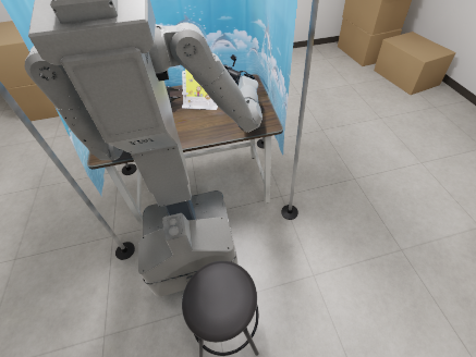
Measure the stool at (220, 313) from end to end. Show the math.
True size: about 42.8 cm
Opposite edges: (215, 261), (224, 355)
Size in the image = sqrt((224 - 215)^2 + (355 - 261)^2) = 94 px
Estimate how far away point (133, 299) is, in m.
1.659
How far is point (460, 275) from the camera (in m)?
1.710
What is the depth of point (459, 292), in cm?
164.7
